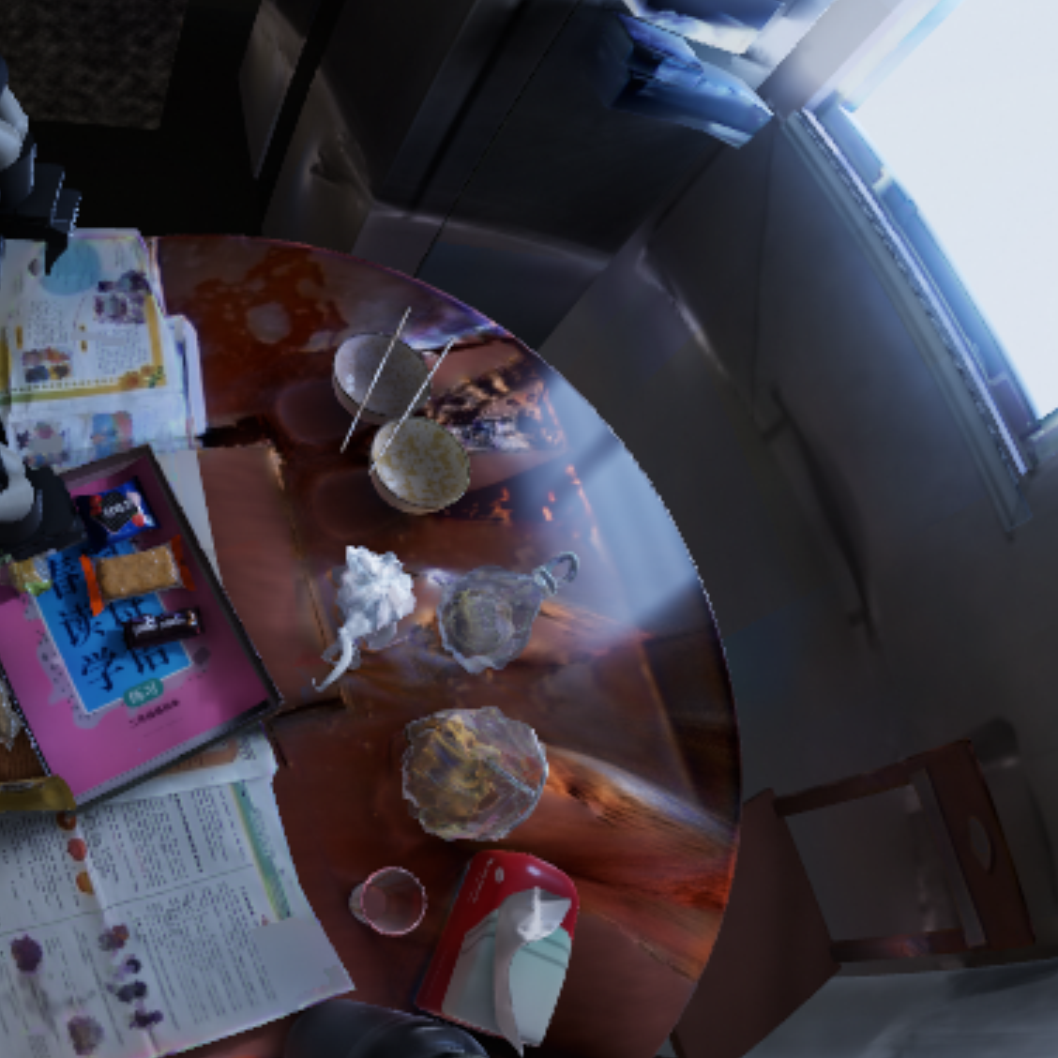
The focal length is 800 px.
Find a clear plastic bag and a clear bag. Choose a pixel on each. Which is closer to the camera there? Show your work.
Clear plastic bag: pixel (499, 620), depth: about 80.7 cm
Clear bag: pixel (454, 783), depth: about 73.2 cm
Comparison: 73.2 < 80.7
Closer to the camera: clear bag
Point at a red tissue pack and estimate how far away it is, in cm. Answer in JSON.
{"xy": [491, 952], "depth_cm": 65.0}
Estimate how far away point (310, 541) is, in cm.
85.1
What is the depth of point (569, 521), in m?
1.016
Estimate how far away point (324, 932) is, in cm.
69.3
